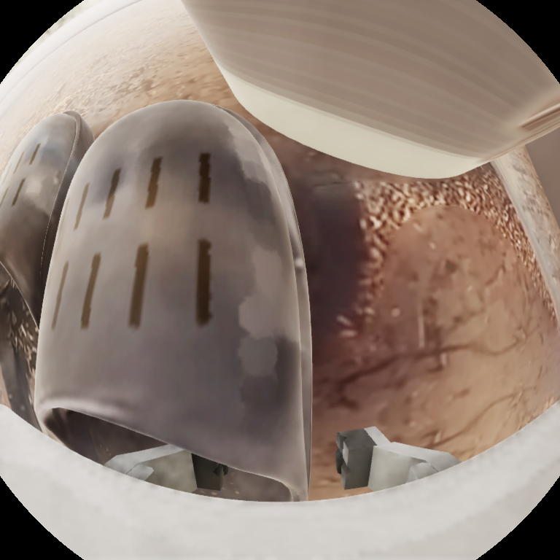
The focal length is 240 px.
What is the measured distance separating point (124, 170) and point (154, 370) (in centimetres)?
6.8

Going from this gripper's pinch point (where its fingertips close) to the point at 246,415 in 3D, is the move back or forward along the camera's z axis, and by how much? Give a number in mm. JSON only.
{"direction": "back", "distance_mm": 30}

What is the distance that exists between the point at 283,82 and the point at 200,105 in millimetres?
37

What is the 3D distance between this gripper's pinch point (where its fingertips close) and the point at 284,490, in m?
0.029

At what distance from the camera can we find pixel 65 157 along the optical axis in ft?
0.322

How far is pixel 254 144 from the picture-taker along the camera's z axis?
8.3 centimetres

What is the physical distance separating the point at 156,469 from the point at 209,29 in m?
0.170

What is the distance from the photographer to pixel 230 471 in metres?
0.079

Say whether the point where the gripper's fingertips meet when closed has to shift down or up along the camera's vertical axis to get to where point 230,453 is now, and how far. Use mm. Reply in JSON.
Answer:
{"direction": "up", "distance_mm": 29}

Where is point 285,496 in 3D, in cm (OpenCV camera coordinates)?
(0.2, 9.7, 7.4)

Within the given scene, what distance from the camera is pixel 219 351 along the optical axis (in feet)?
0.158

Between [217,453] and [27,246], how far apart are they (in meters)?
0.142

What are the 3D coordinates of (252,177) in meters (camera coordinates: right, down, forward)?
(-0.009, -0.034, 0.073)

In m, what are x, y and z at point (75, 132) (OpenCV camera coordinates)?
(-0.157, -0.113, 0.106)

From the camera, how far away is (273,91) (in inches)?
3.41

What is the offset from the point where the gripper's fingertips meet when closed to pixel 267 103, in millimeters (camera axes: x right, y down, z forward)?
(-7, -158, 27)

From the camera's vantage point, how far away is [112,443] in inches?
3.10

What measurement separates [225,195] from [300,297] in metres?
0.042

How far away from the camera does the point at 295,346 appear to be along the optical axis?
0.217 ft

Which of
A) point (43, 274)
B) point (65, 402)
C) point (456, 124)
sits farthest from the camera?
point (43, 274)

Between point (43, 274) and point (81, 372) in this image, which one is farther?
point (43, 274)

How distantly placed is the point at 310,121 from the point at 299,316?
93 millimetres

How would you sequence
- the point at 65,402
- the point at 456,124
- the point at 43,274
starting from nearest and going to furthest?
1. the point at 65,402
2. the point at 456,124
3. the point at 43,274

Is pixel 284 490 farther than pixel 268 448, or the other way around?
pixel 284 490

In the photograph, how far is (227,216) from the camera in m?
0.063

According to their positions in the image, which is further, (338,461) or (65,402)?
(338,461)

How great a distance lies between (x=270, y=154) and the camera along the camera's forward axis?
9.2cm
